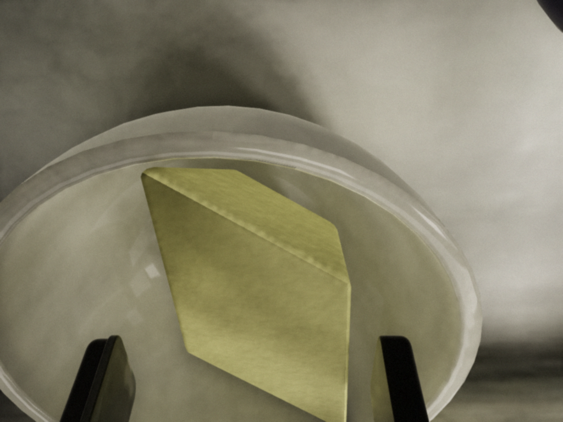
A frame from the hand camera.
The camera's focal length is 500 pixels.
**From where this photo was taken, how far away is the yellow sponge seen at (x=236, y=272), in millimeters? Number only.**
95

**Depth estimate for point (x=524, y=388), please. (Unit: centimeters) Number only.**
20.7

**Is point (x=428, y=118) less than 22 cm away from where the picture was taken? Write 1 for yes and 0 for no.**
1

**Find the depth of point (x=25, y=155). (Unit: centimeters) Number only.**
14.6

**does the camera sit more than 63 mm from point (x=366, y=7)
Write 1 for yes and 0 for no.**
1

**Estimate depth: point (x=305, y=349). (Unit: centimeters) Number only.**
10.8

